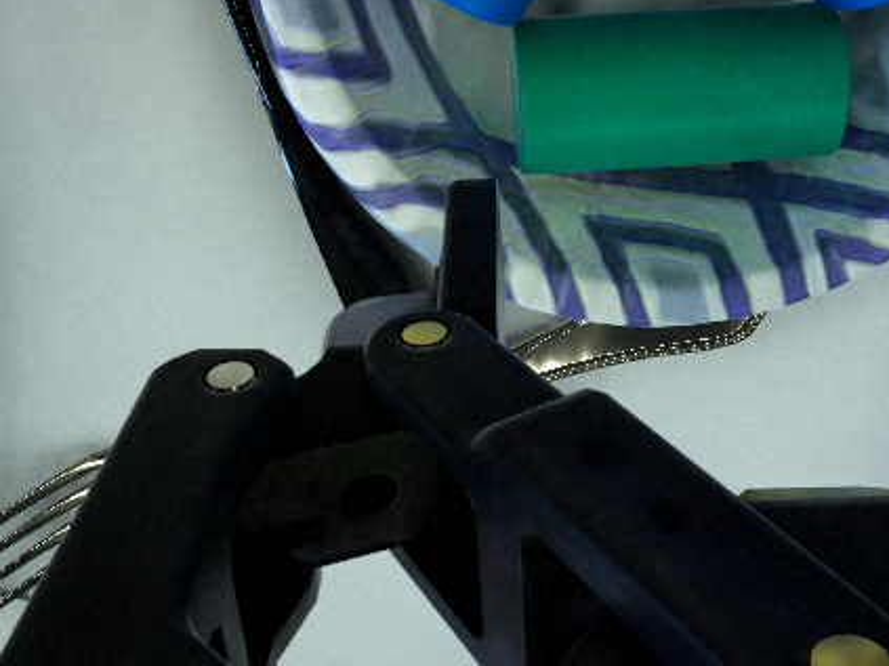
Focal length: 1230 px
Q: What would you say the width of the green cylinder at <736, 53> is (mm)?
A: 29 millimetres
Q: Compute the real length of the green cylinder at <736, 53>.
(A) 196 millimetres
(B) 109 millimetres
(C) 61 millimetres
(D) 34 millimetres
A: (C)
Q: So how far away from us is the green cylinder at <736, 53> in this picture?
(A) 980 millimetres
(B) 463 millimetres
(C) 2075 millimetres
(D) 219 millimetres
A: (D)
